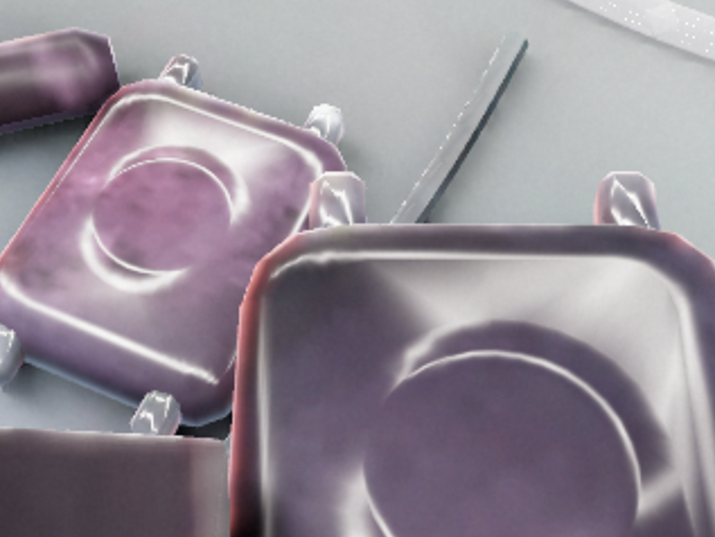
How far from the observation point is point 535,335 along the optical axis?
88 millimetres

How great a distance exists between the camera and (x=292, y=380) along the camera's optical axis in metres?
0.09

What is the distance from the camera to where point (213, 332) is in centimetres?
15.5

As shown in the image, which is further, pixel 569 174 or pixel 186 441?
pixel 569 174

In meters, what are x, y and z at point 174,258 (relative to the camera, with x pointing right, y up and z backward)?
(-0.021, 0.001, -0.159)

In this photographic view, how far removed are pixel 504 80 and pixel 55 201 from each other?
0.199ft

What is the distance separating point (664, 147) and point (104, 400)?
0.08 metres

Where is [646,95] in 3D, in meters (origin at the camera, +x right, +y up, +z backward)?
(0.039, 0.023, -0.182)

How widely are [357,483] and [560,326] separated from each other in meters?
0.02

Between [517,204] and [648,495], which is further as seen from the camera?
[517,204]

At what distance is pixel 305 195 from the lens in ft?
0.54

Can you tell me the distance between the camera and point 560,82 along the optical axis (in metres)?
0.18

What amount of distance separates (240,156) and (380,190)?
20mm

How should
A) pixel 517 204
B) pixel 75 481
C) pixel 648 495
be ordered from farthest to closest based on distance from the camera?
1. pixel 517 204
2. pixel 648 495
3. pixel 75 481

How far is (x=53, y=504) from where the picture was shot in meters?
0.04

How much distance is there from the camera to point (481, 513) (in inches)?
3.18

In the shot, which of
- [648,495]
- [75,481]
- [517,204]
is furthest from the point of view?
[517,204]

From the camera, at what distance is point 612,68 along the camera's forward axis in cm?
18.5

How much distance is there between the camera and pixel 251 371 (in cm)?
8.9

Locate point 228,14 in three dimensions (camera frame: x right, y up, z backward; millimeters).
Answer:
(-18, 36, -192)
